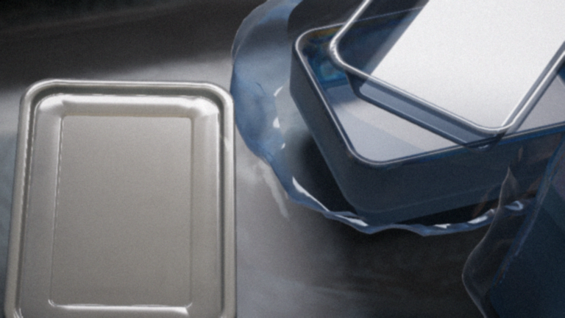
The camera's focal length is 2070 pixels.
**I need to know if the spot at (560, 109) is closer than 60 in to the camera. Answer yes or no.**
Yes

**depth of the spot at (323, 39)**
41 in

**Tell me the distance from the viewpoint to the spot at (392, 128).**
41 in

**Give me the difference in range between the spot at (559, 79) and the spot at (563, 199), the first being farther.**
6 in

